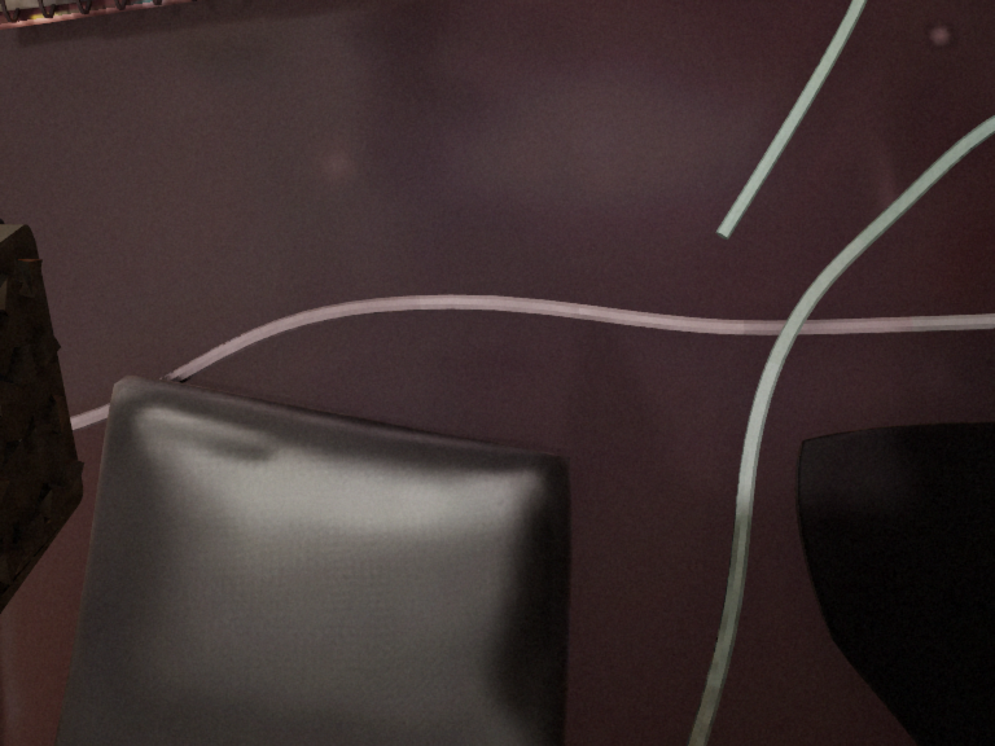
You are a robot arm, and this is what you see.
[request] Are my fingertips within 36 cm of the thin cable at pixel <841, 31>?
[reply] Yes
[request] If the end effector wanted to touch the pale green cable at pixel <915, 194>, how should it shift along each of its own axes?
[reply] 7.9 cm to the right, 3.9 cm down, 18.1 cm forward
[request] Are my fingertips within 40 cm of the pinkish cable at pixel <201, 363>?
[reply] Yes
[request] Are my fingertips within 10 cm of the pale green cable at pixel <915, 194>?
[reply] No
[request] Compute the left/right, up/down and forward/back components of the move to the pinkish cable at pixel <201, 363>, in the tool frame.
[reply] 8.4 cm to the left, 7.3 cm down, 15.3 cm forward
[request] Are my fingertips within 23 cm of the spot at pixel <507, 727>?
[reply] Yes
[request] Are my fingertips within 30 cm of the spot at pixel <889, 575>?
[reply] Yes
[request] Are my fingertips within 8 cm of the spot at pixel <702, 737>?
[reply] No
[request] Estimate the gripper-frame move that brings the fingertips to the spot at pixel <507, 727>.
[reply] 1.0 cm to the left, 12.0 cm down, 8.9 cm forward
